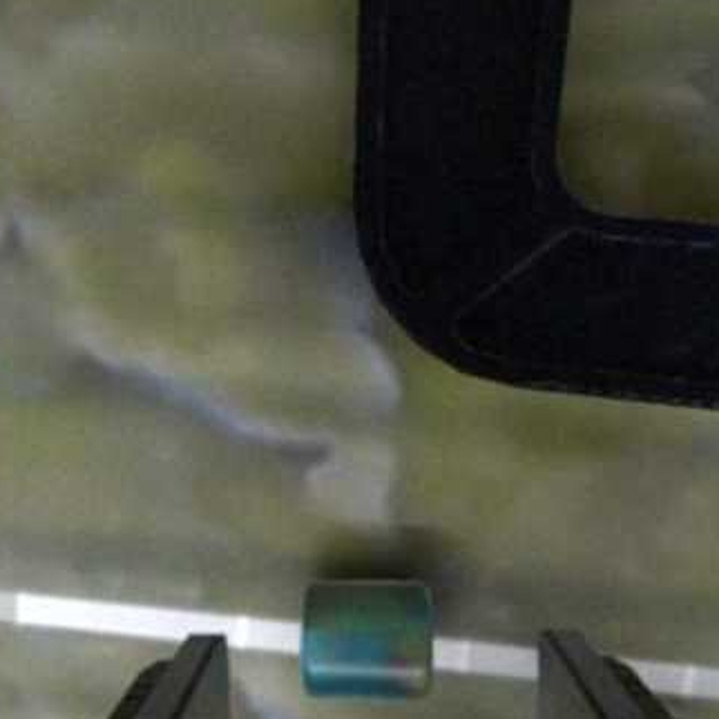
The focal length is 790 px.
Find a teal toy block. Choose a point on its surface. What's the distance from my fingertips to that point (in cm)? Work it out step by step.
Where the fingertips would meet: pixel (382, 686), depth ≈ 14.6 cm
Teal toy block: pixel (358, 641), depth ≈ 16.4 cm
Forward = object depth − fingertip depth = 16.4 − 14.6 = 1.8 cm
Right of the fingertips ≈ -0.4 cm
Down from the fingertips ≈ -0.2 cm
Distance = √(forward² + right² + down²) = √(1.8² + (-0.4)² + (-0.2)²) = 1.9 cm
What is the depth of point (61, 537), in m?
0.187
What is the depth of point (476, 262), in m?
0.147
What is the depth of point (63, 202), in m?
0.171
